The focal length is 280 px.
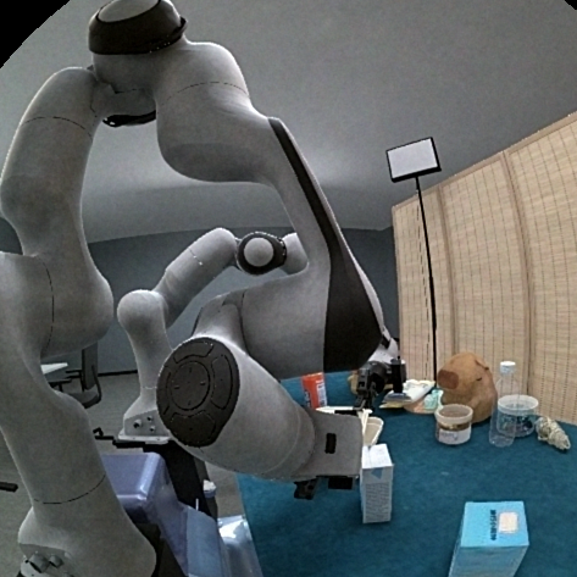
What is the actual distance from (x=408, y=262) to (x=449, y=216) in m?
0.448

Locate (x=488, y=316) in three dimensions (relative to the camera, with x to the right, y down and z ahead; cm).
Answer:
(94.4, 10.8, 108.5)

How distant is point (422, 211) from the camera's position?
1.240m

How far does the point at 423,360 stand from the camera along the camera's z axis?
1.535 m

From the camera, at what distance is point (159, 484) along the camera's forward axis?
41.0 centimetres

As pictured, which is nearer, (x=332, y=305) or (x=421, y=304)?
(x=332, y=305)

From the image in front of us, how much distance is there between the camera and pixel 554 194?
683 mm

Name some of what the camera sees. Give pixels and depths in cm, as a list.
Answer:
- brown jar [451,438]: 44.7 cm
- blue box [493,532]: 13.6 cm
- clear plastic bottle [505,398]: 38.5 cm

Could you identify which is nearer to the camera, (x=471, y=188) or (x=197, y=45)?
(x=197, y=45)

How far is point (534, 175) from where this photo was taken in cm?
76.1

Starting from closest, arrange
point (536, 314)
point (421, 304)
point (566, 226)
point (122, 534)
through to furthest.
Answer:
1. point (122, 534)
2. point (566, 226)
3. point (536, 314)
4. point (421, 304)

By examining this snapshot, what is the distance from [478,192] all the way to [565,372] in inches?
36.05

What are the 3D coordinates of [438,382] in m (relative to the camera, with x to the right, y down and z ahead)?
(0.354, 0.217, 0.568)

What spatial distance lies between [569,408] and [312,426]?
3.712 ft

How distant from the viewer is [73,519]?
0.153 m

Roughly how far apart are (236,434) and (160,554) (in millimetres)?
322

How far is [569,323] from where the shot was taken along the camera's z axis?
652 millimetres

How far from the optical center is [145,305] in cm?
59.1
